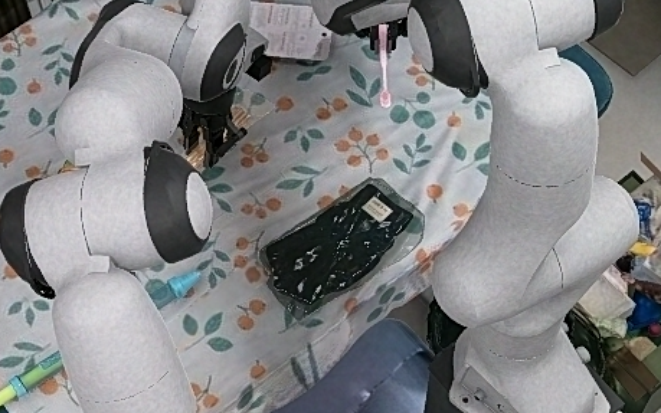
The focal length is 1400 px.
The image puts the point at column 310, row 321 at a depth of six feet.
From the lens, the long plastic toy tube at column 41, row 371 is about six feet away.
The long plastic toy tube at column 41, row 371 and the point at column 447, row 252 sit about two feet from each other.
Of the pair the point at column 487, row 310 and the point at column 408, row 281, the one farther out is the point at column 408, row 281.
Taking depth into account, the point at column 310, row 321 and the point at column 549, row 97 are two feet apart.
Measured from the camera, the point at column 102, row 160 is five feet away.
